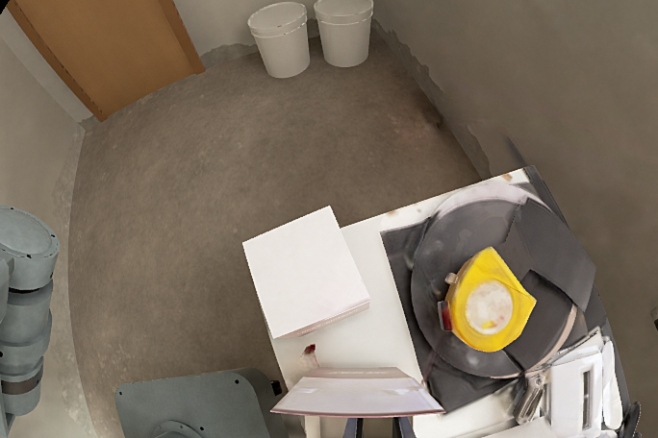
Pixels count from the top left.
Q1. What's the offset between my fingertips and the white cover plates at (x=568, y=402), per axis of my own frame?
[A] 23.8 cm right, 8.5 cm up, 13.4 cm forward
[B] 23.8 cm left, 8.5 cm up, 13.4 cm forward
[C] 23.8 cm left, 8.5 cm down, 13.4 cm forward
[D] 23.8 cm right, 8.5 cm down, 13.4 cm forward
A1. [D] 23.8 cm right, 8.5 cm down, 13.4 cm forward

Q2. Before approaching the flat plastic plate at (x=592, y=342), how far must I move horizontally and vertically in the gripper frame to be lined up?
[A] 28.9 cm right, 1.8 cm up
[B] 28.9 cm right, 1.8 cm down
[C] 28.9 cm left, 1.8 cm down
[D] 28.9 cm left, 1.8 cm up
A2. [B] 28.9 cm right, 1.8 cm down

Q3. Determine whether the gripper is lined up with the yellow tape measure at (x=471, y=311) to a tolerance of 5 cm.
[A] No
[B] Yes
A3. [A] No

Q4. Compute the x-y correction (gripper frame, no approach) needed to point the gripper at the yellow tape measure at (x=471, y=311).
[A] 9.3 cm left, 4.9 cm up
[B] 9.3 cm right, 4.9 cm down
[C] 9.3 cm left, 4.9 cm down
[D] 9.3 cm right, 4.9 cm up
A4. [D] 9.3 cm right, 4.9 cm up

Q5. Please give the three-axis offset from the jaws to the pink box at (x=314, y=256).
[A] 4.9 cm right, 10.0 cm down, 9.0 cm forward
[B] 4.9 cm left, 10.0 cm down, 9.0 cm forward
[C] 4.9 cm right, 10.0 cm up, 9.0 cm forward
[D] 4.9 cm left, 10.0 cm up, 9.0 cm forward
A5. [D] 4.9 cm left, 10.0 cm up, 9.0 cm forward

